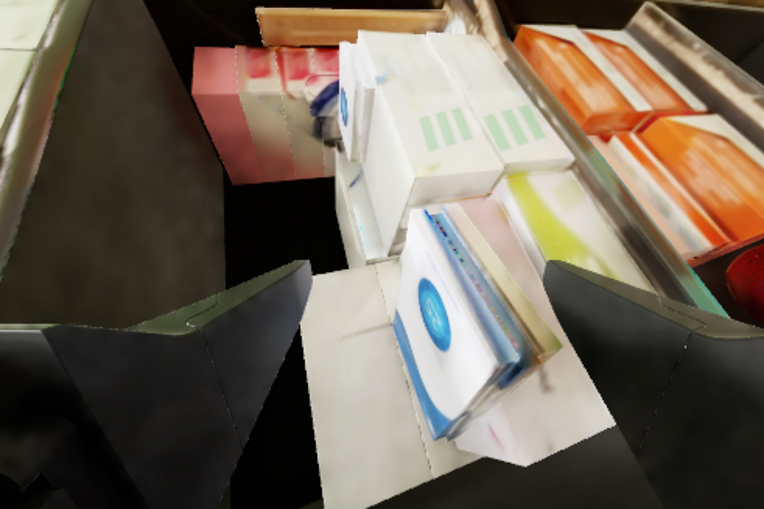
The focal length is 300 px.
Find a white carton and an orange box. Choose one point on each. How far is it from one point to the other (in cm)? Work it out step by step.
White carton: at (350, 400), depth ≈ 23.1 cm
Orange box: at (725, 161), depth ≈ 34.6 cm
Difference in the image plane ≈ 47.0 cm
Depth difference = 34.6 − 23.1 = 11.5 cm
Straight-line distance = √(difference in the image plane² + depth difference²) = √(47.0² + 11.5²) = 48.4 cm
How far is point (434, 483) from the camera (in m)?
0.245
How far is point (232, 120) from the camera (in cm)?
33.5
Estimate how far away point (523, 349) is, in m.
0.114
